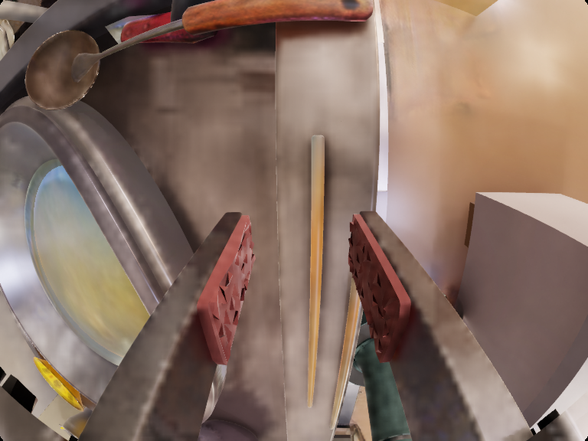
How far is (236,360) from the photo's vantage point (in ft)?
0.996

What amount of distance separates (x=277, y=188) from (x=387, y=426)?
2.529ft

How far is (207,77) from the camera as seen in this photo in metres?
0.206

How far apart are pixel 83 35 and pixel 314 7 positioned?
0.900 feet

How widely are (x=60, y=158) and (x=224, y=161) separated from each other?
0.177 m

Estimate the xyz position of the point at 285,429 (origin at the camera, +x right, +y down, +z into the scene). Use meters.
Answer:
(-0.016, 0.388, 0.355)

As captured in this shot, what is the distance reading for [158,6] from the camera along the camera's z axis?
17.5cm

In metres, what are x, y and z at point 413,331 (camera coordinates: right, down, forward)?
(0.019, 0.017, 0.034)

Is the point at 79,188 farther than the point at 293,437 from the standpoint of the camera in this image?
No

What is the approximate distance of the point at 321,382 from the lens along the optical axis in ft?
0.708

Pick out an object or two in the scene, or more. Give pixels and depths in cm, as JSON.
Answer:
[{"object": "long ladle", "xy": [71, 62], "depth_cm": 17.4}, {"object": "long wooden chopstick", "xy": [346, 349], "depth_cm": 18.7}, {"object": "yellow patterned bowl", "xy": [70, 396], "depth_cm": 42.2}]

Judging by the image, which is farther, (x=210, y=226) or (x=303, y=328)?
(x=210, y=226)

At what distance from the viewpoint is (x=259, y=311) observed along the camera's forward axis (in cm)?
27.3

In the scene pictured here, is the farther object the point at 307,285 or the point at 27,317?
the point at 27,317

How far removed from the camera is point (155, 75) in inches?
8.19

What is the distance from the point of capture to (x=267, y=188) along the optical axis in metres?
0.232

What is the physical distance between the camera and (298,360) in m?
0.211

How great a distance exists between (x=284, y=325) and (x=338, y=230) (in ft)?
0.316
